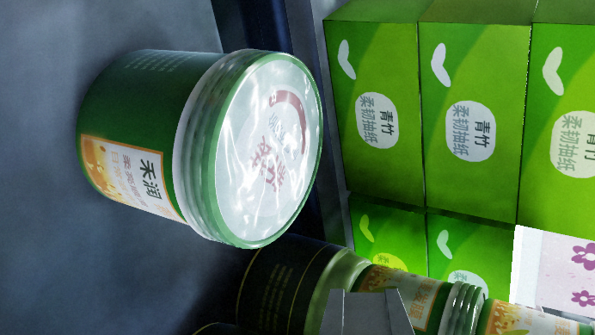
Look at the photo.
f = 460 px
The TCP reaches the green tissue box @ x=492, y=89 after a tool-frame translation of 10.5 cm to the right, 7.0 cm up and 20.7 cm forward.
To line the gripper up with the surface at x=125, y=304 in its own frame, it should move 13.8 cm to the left and 5.2 cm down.
